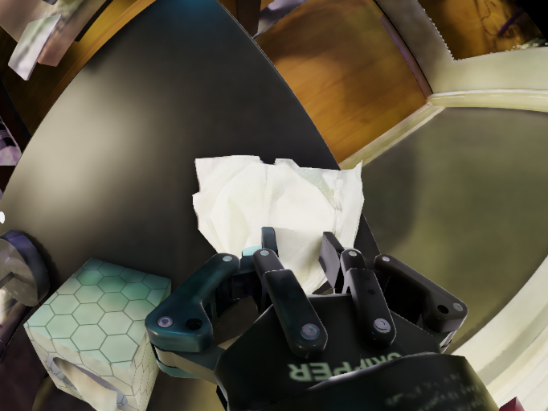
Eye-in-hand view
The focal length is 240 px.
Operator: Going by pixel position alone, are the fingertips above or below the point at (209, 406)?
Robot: above
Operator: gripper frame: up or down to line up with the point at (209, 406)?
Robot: down
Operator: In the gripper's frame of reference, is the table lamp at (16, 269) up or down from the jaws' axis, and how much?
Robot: 6.7 cm down
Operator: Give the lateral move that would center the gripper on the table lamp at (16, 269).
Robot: 36.0 cm to the left
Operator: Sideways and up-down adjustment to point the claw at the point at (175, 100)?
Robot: 9.7 cm to the left; 10.2 cm up
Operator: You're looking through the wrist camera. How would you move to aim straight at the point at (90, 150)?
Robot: 19.4 cm to the left; 6.6 cm up
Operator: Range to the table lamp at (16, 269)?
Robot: 22.8 cm
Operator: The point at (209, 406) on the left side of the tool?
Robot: yes
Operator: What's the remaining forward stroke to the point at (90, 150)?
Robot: 7.0 cm
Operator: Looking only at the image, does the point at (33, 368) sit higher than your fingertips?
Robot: no
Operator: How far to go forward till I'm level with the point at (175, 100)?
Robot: 7.0 cm
